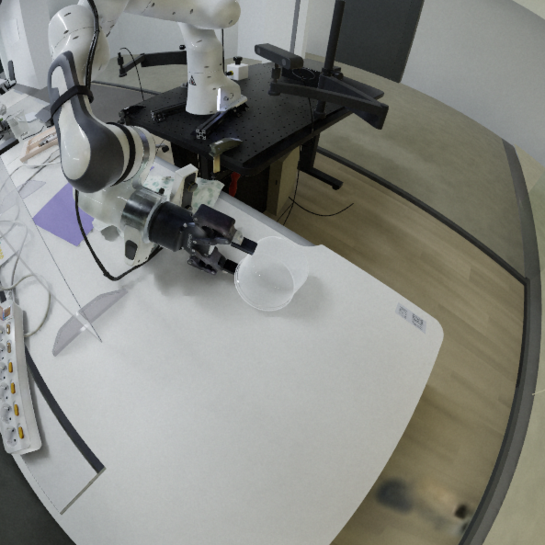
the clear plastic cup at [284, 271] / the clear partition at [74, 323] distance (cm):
37.9
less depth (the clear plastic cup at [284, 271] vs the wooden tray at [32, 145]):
clear plastic cup
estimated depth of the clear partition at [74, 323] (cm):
39.2
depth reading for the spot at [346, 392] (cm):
40.9
